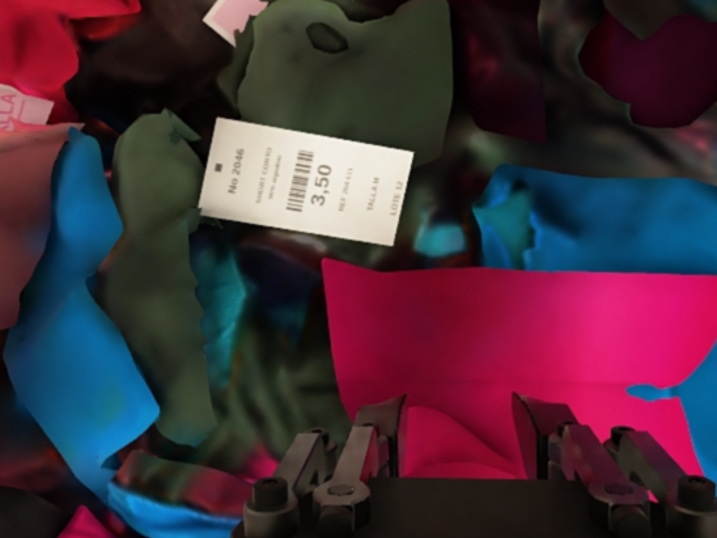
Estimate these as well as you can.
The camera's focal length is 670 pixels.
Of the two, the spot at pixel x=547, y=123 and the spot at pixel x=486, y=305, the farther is the spot at pixel x=547, y=123.
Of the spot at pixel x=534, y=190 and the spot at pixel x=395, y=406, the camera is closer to the spot at pixel x=395, y=406.
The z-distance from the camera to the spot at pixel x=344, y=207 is 30 cm.
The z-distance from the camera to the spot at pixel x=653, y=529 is 12 cm.
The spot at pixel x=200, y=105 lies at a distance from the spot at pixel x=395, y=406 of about 19 cm.
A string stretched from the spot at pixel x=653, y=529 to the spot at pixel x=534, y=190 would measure 21 cm.
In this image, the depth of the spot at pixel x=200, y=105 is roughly 32 cm.
